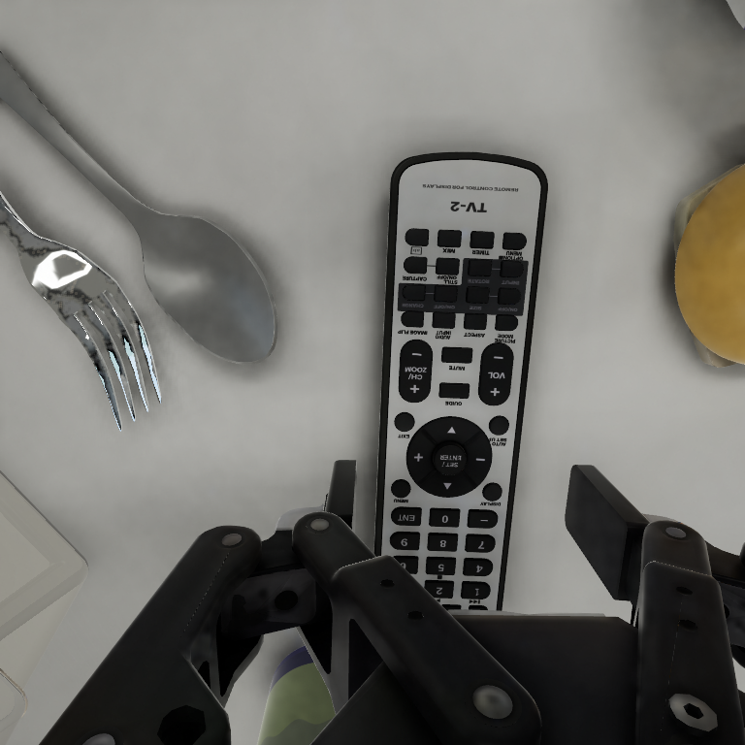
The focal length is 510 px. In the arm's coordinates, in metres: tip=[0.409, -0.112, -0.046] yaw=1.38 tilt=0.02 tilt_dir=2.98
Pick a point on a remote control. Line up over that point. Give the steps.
Remote control: pixel (449, 477)
Going straight down, the gripper lands at: (450, 465)
Error right in the image ≈ 0.000 m
Error up in the image ≈ -0.005 m
Image right, in the arm's axes = (cos(yaw), sin(yaw)) = (cos(1.38), sin(1.38)) = (0.190, 0.982)
Image up, in the arm's axes = (-sin(yaw), cos(yaw)) = (-0.982, 0.190)
Move = error right × image right + error up × image up = 0.000 × (0.190, 0.982) + (-0.005) × (-0.982, 0.190) = (0.005, -0.001) m
Goal = tip + move = (0.409, -0.112) + (0.005, -0.001) = (0.414, -0.113) m
Length of the move = √(0.005² + (-0.001)²) = 0.005 m
Already lined up (within 0.02 m)? 0.005 < 0.02, so yes
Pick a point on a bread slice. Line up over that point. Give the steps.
Bread slice: pixel (692, 204)
Going straight down, the gripper lands at: (450, 465)
Error right in the image ≈ 0.079 m
Error up in the image ≈ 0.092 m
Image right, in the arm's axes = (cos(yaw), sin(yaw)) = (cos(1.38), sin(1.38)) = (0.190, 0.982)
Image up, in the arm's axes = (-sin(yaw), cos(yaw)) = (-0.982, 0.190)
Move = error right × image right + error up × image up = 0.079 × (0.190, 0.982) + 0.092 × (-0.982, 0.190) = (-0.075, 0.095) m
Goal = tip + move = (0.409, -0.112) + (-0.075, 0.095) = (0.334, -0.017) m
Length of the move = √((-0.075)² + 0.095²) = 0.121 m
Already lined up (within 0.02 m)? 0.121 ≥ 0.02, so no
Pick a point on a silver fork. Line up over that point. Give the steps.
Silver fork: pixel (52, 272)
Going straight down, the gripper lands at: (450, 465)
Error right in the image ≈ -0.142 m
Error up in the image ≈ 0.062 m
Image right, in the arm's axes = (cos(yaw), sin(yaw)) = (cos(1.38), sin(1.38)) = (0.190, 0.982)
Image up, in the arm's axes = (-sin(yaw), cos(yaw)) = (-0.982, 0.190)
Move = error right × image right + error up × image up = -0.142 × (0.190, 0.982) + 0.062 × (-0.982, 0.190) = (-0.088, -0.128) m
Goal = tip + move = (0.409, -0.112) + (-0.088, -0.128) = (0.321, -0.240) m
Length of the move = √((-0.088)² + (-0.128)²) = 0.155 m
Already lined up (within 0.02 m)? 0.155 ≥ 0.02, so no
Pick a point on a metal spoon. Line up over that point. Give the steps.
Metal spoon: pixel (218, 314)
Going straight down, the gripper lands at: (450, 465)
Error right in the image ≈ -0.084 m
Error up in the image ≈ 0.049 m
Image right, in the arm's axes = (cos(yaw), sin(yaw)) = (cos(1.38), sin(1.38)) = (0.190, 0.982)
Image up, in the arm's axes = (-sin(yaw), cos(yaw)) = (-0.982, 0.190)
Move = error right × image right + error up × image up = -0.084 × (0.190, 0.982) + 0.049 × (-0.982, 0.190) = (-0.064, -0.073) m
Goal = tip + move = (0.409, -0.112) + (-0.064, -0.073) = (0.345, -0.185) m
Length of the move = √((-0.064)² + (-0.073)²) = 0.097 m
Already lined up (within 0.02 m)? 0.097 ≥ 0.02, so no
